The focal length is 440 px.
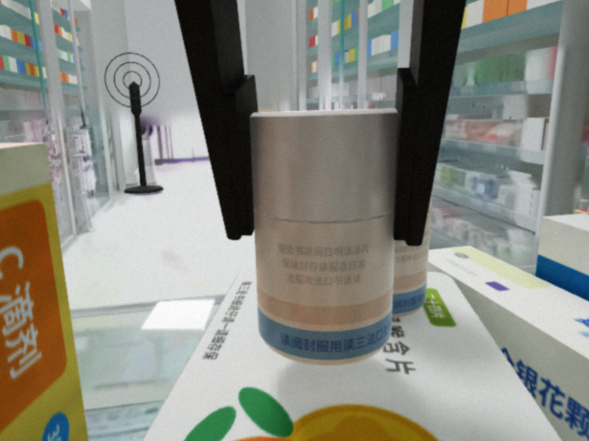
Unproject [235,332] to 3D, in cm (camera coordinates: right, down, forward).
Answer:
(-2.2, 4.2, 16.5)

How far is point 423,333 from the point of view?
0.540 feet

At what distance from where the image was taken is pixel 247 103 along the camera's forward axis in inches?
4.60

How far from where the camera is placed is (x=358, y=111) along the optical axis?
4.08 inches

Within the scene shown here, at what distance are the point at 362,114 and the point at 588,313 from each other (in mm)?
140

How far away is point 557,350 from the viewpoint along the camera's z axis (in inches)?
6.36

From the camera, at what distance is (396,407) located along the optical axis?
0.12 metres

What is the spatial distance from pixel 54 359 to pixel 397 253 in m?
0.12

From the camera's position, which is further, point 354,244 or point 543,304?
point 543,304

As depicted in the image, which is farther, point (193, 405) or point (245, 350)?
point (245, 350)

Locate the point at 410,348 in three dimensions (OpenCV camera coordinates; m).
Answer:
(0.040, 0.044, 0.155)

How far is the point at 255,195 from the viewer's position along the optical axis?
12.0 cm

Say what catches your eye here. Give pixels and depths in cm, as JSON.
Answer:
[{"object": "pill bottle", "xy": [340, 293], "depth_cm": 11.3}]

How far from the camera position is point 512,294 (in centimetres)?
19.8

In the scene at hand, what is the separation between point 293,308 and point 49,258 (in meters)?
0.06

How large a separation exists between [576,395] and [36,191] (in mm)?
177

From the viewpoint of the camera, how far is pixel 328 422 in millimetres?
119

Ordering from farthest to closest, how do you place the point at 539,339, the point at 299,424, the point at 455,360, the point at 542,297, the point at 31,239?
the point at 542,297, the point at 539,339, the point at 455,360, the point at 299,424, the point at 31,239
